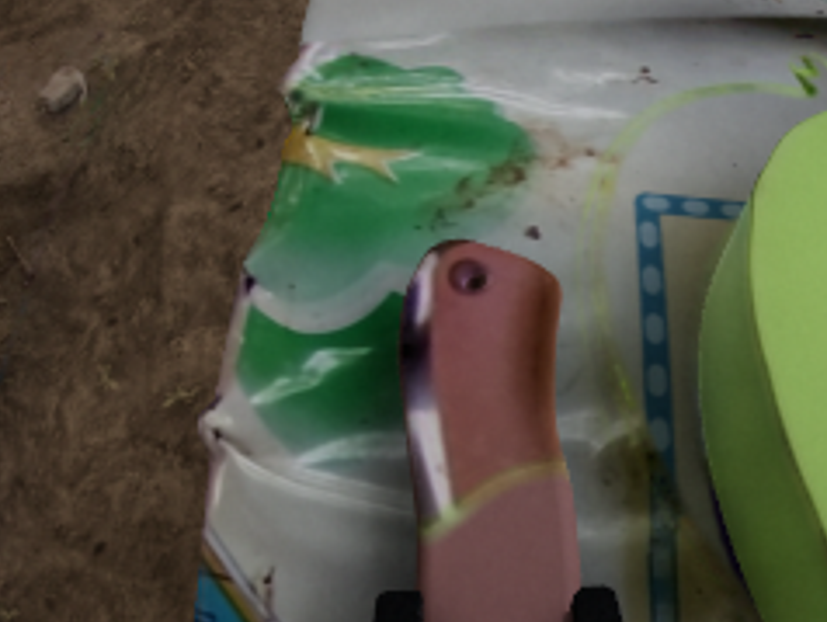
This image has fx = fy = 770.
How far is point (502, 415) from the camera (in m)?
0.139
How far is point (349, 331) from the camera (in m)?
0.180
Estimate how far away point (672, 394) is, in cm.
17.2
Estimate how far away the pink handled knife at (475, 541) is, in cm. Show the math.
True span ~ 2.8 cm
Opposite edges: (417, 545), (576, 535)
Span in the image = sqrt((576 - 417)**2 + (545 - 535)**2) = 159 px
Depth = focal length * true span / span in the image = 770 * 2.8 / 159 = 13.6 cm
